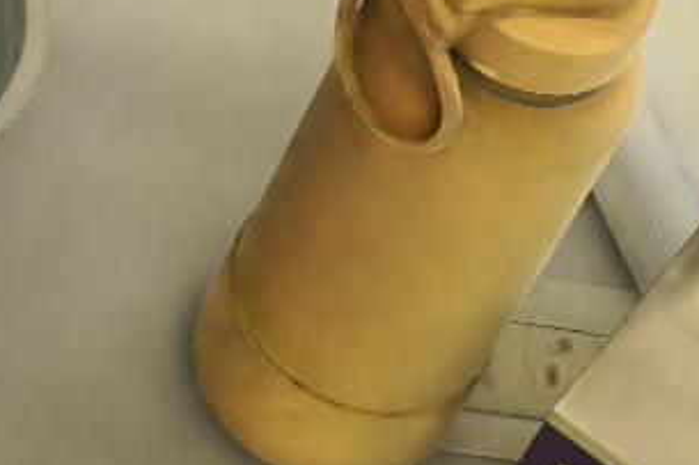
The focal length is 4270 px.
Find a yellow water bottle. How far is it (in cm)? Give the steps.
Position in the image: (381, 259)
Endpoints: (284, 153), (526, 294)
Size in the image = √((526 - 284)² + (294 - 153)²) = 280 px
Actual size ≈ 8.9 cm
Distance from the camera = focal length × actual size / size in the image = 4270 × 8.9 / 280 = 135.7 cm
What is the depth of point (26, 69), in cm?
140.6
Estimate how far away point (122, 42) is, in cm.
150.6
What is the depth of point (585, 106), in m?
1.290
